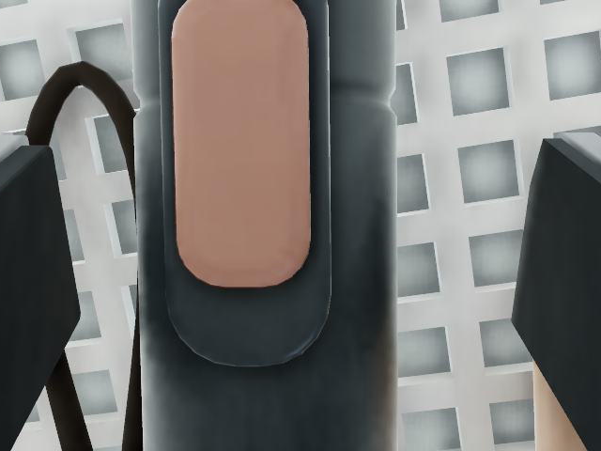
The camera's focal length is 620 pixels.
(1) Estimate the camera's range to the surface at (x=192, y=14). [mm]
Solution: 48 mm.
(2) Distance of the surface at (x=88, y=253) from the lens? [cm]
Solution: 10.2 cm.
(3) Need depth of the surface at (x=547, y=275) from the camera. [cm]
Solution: 6.7 cm.
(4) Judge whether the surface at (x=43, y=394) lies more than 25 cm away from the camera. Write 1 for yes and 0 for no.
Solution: 0
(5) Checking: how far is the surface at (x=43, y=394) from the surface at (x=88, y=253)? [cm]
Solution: 2.7 cm.
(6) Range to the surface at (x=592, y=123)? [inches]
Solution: 3.6 in.
